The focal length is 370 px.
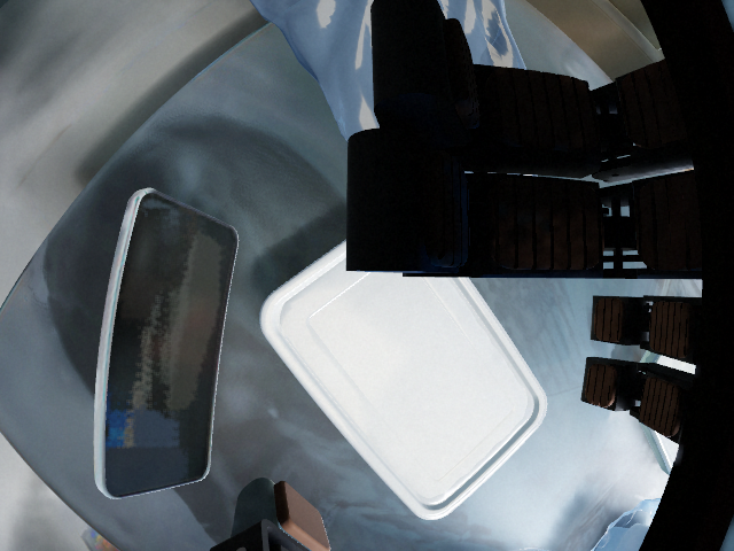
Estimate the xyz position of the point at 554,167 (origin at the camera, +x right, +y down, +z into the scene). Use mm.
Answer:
(42, -24, 73)

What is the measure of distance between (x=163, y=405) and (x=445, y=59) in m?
0.177

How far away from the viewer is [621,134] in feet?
0.226

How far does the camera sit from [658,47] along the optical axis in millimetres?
303

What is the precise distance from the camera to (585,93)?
0.209 ft

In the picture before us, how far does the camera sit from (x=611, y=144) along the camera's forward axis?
71mm

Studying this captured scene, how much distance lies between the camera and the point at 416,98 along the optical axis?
4.6 centimetres

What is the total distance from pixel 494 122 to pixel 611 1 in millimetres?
482

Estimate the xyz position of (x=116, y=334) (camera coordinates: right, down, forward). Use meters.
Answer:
(-0.105, 0.025, 0.130)

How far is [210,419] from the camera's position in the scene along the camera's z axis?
0.589 ft

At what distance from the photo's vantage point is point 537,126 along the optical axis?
0.211 feet

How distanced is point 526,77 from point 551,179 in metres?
0.022

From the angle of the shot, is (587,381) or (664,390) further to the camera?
(587,381)

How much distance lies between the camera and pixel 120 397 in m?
0.130

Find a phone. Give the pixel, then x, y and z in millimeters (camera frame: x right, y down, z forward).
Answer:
(173,348), at (-92, 35, 159)

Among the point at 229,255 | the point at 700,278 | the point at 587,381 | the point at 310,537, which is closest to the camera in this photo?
the point at 700,278

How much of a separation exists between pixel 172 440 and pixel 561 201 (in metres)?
0.188

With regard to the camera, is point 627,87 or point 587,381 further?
point 587,381
